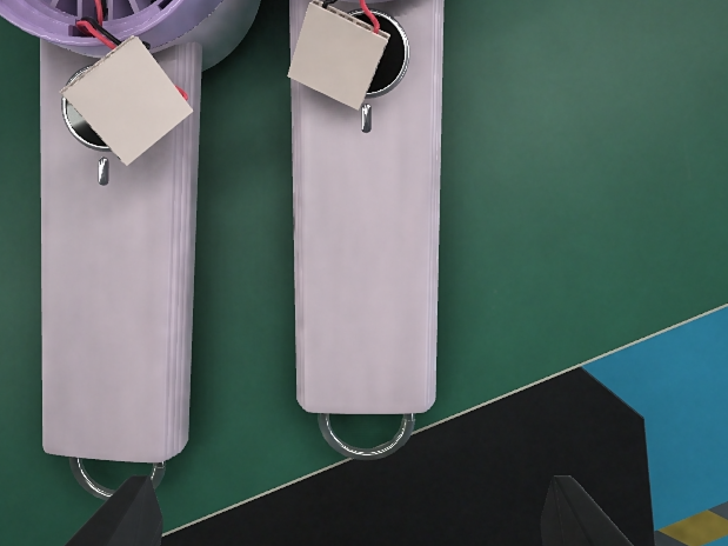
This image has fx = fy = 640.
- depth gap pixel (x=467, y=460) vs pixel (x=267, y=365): 17.9 inches
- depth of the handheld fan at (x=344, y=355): 7.1 inches
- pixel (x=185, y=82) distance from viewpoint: 6.7 inches
